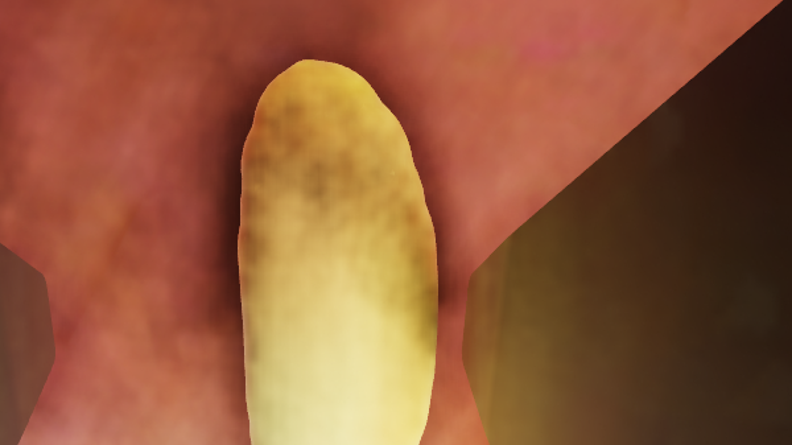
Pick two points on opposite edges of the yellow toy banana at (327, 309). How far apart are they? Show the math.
Actual size ≈ 2.2 cm
Opposite edges: (243, 314), (438, 304)
Size in pixels = √((438 - 243)² + (314 - 304)²) = 195 px
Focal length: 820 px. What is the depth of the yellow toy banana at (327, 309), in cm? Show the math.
Depth = focal length × actual size / size in pixels = 820 × 2.2 / 195 = 9.3 cm
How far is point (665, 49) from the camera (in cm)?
9.2
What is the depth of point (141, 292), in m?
0.115
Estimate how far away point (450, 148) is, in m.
0.100
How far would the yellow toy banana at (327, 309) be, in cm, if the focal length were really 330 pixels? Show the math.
Depth = focal length × actual size / size in pixels = 330 × 2.2 / 195 = 3.7 cm
